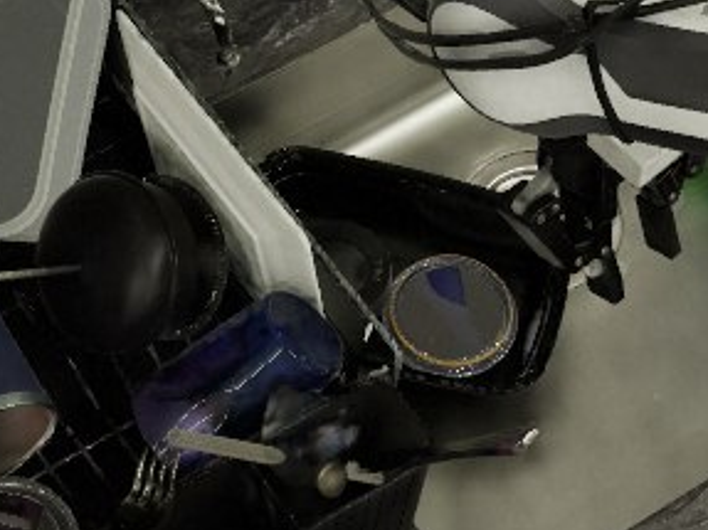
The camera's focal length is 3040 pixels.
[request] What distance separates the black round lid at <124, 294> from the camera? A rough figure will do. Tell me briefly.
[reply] From the viewpoint of this photo, the black round lid at <124, 294> is 1.7 m away.
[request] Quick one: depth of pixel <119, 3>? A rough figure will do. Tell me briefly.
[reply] The range from the camera to pixel <119, 3> is 1.8 m.
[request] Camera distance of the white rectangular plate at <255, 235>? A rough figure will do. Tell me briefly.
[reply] The z-distance from the camera to the white rectangular plate at <255, 235> is 1.7 m.
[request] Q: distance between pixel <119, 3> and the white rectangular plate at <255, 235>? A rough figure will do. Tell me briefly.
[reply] The distance from pixel <119, 3> to the white rectangular plate at <255, 235> is 0.2 m.
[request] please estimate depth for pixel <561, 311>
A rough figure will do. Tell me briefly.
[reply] In this image, the depth of pixel <561, 311> is roughly 2.0 m.
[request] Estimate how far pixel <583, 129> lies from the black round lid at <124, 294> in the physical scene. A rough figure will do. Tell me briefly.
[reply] Measured in 3D, the distance from the black round lid at <124, 294> to pixel <583, 129> is 0.4 m.
